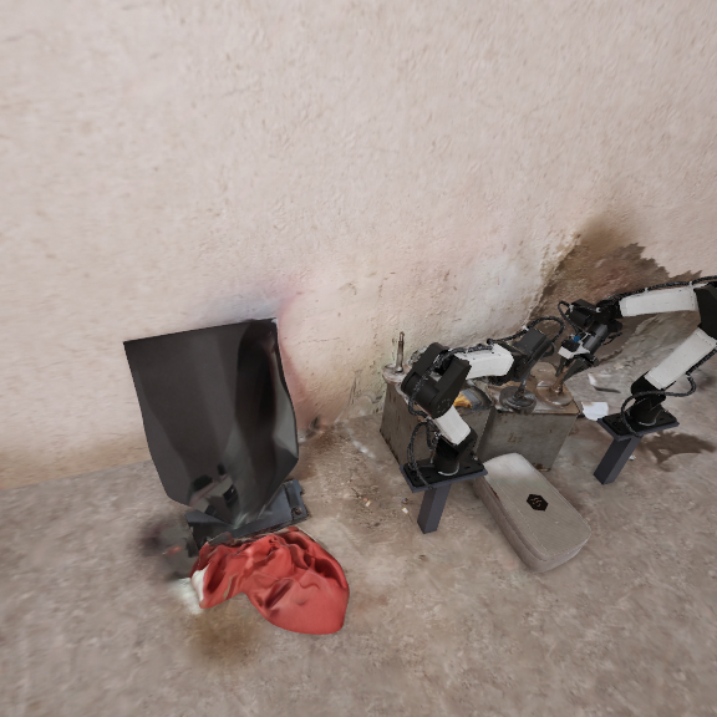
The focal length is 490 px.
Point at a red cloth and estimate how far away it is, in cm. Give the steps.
Location: (313, 596)
Opposite edges: (199, 554), (349, 592)
Apparent span = sqrt((349 - 199)**2 + (592 - 554)**2) = 155 px
Actual span ~ 41.2 cm
Depth = focal length * actual span / apparent span = 490 * 41.2 / 155 = 130.2 cm
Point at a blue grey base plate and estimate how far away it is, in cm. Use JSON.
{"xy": [288, 508], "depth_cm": 143.3}
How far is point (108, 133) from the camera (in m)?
1.008
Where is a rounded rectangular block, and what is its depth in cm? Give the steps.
Location: (513, 507)
Opposite edges: (502, 533), (553, 487)
Apparent span = sqrt((553 - 502)**2 + (533 - 487)**2) = 69 px
Actual span ~ 20.1 cm
Depth = focal length * actual span / apparent span = 490 * 20.1 / 69 = 142.7 cm
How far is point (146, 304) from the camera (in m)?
1.264
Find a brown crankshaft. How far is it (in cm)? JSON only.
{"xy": [555, 392], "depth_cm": 144.0}
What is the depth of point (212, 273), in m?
1.263
